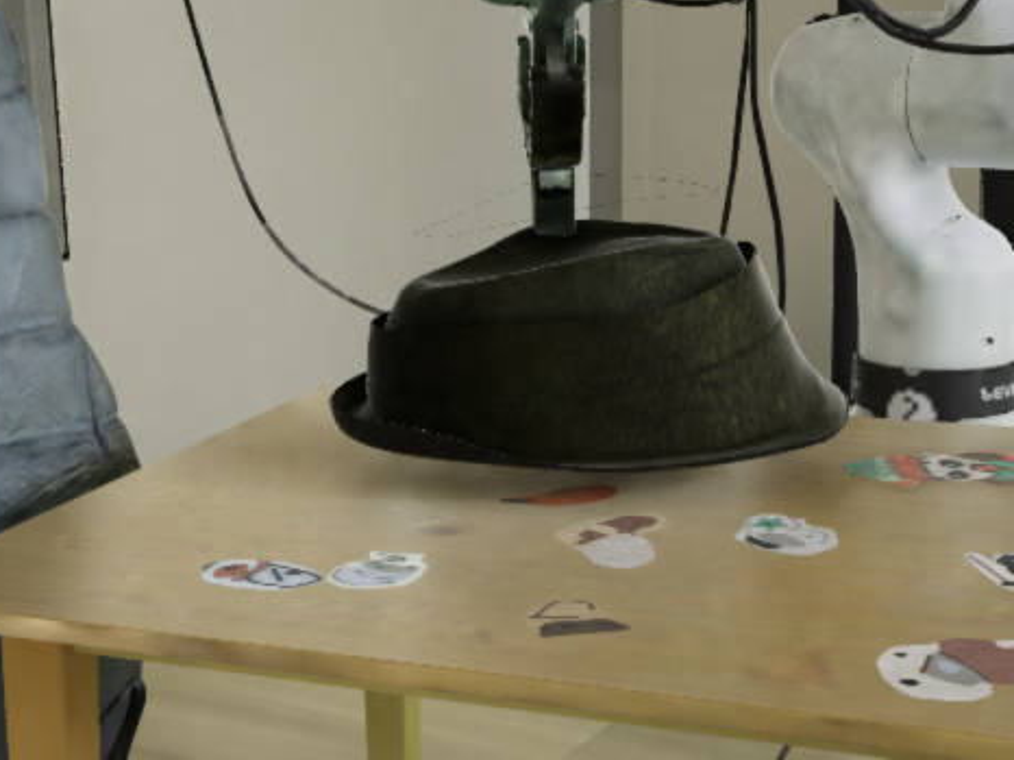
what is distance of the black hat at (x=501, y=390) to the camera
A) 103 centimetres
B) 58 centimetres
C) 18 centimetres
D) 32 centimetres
A)
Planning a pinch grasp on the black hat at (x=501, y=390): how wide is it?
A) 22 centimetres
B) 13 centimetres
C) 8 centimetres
A)
